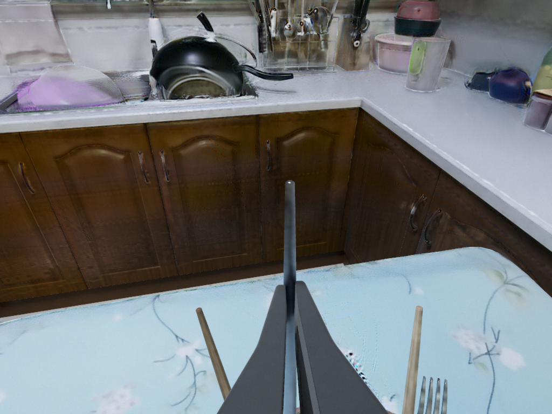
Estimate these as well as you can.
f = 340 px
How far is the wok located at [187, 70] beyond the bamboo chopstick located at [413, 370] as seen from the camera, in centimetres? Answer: 88.4 cm
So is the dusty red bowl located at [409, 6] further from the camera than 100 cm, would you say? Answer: yes
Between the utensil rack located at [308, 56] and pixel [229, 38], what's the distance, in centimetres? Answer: 36.7 cm
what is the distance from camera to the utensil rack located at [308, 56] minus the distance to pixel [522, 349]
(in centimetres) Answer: 101.5 cm
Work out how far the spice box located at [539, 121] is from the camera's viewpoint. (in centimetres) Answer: 91.8 cm
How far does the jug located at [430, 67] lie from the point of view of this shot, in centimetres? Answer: 117.4 cm
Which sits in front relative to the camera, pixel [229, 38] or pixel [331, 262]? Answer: pixel [229, 38]
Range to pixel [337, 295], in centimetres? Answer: 51.4 cm
